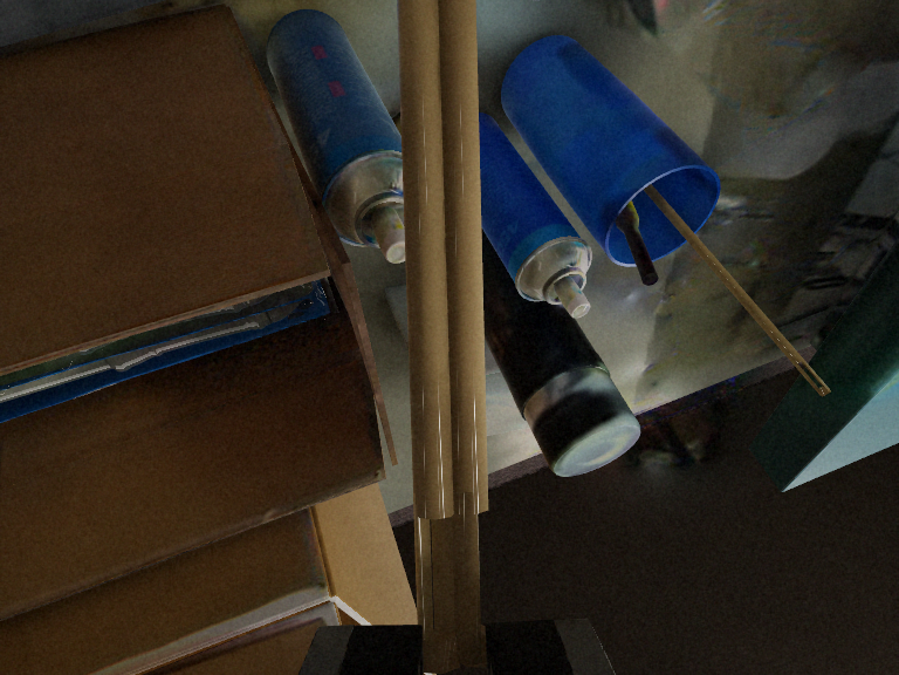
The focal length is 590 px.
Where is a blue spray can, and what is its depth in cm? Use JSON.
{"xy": [547, 245], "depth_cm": 34.9}
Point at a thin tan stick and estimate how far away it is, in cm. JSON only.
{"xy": [720, 273], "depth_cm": 35.4}
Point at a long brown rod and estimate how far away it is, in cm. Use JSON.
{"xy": [471, 403], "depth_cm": 8.1}
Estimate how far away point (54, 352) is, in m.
0.202
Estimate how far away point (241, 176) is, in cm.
25.1
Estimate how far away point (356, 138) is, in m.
0.266
